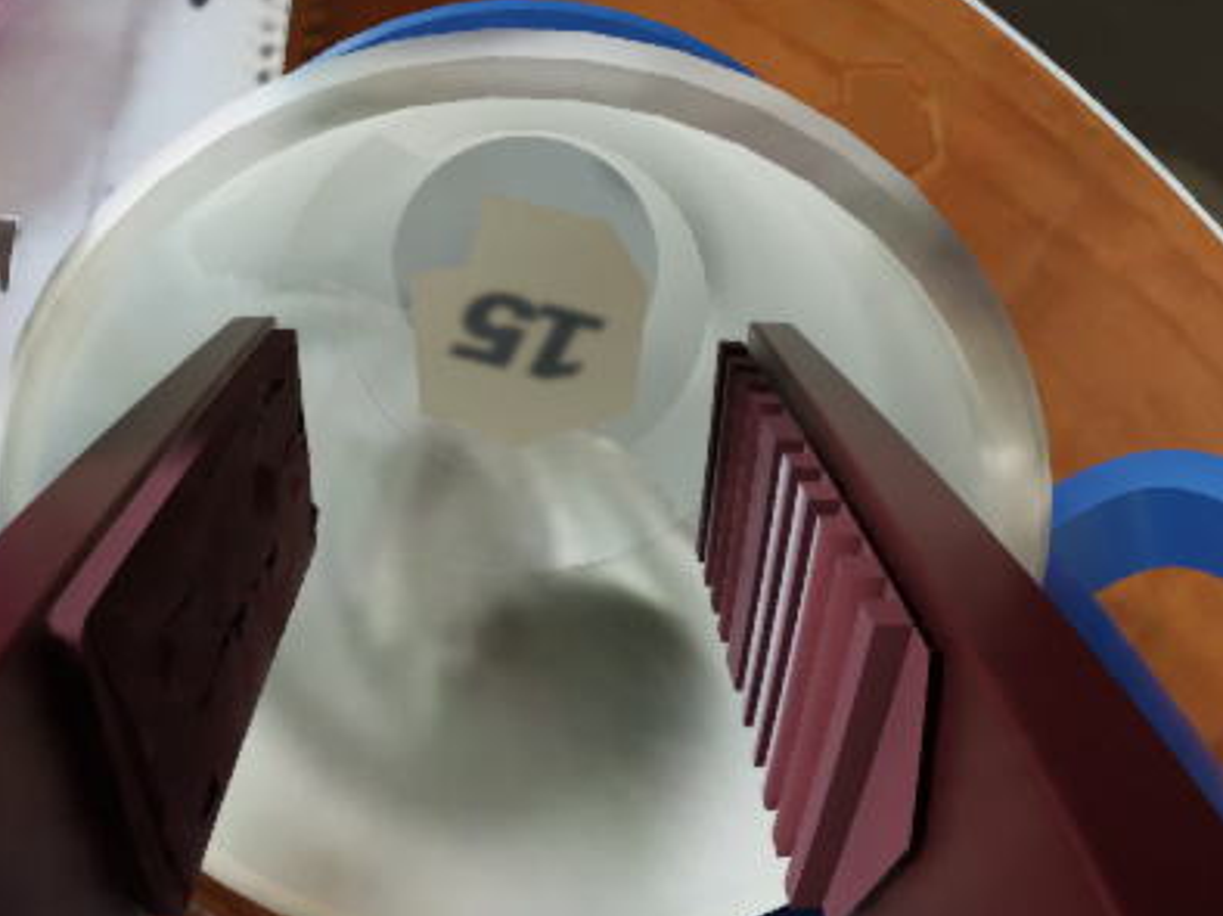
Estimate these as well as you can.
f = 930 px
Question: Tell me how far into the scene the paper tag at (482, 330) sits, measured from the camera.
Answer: 11.1 centimeters.

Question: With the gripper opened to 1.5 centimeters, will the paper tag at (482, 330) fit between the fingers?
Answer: No.

